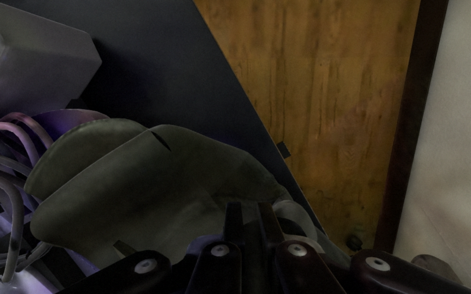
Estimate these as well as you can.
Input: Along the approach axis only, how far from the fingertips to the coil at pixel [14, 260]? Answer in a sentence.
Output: Counting only the direction the gripper points, the coil at pixel [14, 260] is ahead of the jaw tips by 39 mm.
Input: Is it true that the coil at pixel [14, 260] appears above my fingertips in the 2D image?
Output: No.
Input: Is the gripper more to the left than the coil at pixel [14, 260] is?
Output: no
